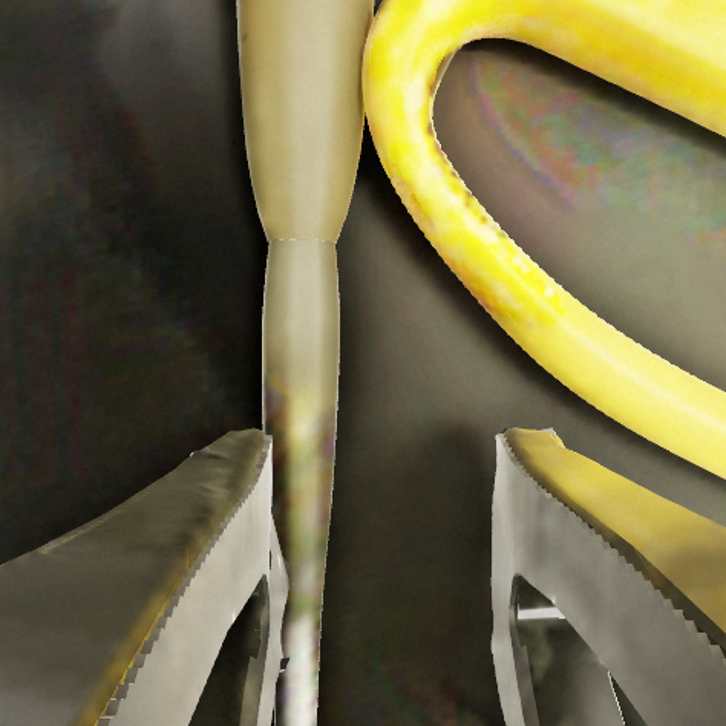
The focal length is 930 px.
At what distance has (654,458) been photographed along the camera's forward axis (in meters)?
0.097

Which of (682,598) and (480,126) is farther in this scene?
(480,126)

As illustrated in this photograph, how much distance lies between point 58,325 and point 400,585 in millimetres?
45

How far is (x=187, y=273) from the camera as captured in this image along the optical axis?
0.097 m

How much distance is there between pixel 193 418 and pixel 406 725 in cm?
3.9

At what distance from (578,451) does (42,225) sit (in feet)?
0.199

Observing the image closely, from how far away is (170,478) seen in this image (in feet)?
0.216

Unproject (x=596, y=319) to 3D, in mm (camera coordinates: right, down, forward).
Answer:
(22, -4, 88)

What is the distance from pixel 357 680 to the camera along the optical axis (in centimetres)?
9.6

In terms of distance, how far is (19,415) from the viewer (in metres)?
0.096

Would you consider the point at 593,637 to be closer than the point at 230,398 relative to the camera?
Yes

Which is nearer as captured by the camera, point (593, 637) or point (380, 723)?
point (593, 637)

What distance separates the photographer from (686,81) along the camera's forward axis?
0.089 meters

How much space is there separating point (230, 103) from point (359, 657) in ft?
0.195

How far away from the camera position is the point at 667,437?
8.8 centimetres

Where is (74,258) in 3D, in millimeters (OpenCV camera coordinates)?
(-30, -11, 97)

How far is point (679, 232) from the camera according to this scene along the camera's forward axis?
0.098 m

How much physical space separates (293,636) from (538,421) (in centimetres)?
3.3

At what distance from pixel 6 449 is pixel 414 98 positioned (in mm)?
54

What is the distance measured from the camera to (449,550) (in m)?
0.097

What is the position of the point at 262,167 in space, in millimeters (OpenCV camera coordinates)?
(-10, -19, 90)
